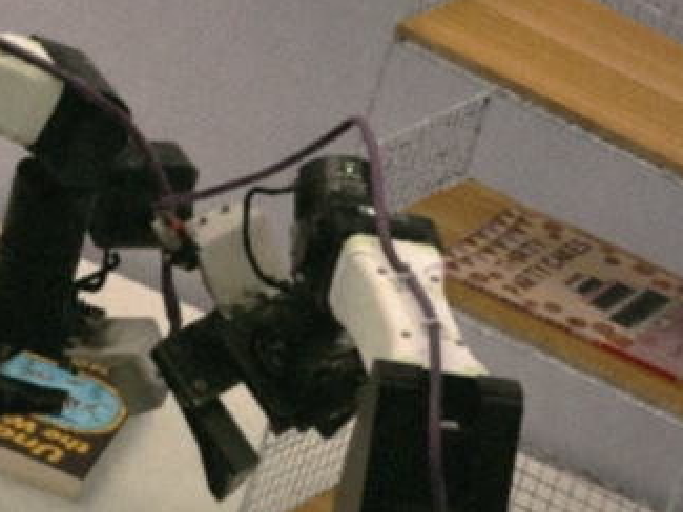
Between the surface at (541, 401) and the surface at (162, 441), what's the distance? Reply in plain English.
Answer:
Somewhere around 0.31 meters.
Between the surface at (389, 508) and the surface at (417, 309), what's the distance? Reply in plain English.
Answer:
Somewhere around 0.15 meters.
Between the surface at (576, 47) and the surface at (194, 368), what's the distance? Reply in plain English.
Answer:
Somewhere around 0.41 meters.
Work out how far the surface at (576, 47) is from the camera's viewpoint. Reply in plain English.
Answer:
Estimated at 4.32 meters.
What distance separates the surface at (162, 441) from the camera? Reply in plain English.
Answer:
It's about 4.56 meters away.
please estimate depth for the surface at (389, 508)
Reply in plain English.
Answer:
The depth is 3.72 meters.
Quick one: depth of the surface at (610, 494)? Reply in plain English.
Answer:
Approximately 4.67 meters.
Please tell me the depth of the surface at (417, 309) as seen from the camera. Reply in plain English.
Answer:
3.82 meters from the camera.
